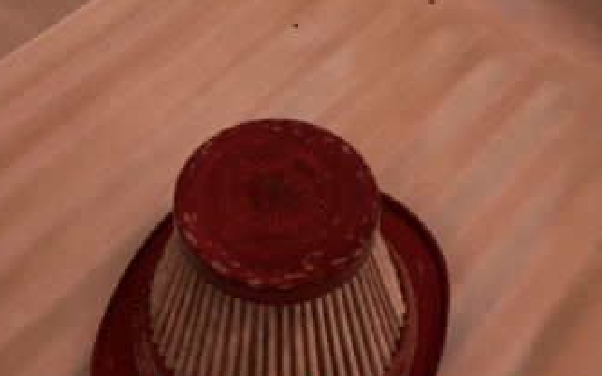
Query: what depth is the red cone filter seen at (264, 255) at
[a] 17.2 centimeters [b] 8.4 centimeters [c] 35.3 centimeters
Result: a
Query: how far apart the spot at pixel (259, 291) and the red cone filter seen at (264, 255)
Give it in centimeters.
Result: 0.8 centimeters
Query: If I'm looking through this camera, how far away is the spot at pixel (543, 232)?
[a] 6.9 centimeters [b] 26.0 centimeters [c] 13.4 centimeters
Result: b
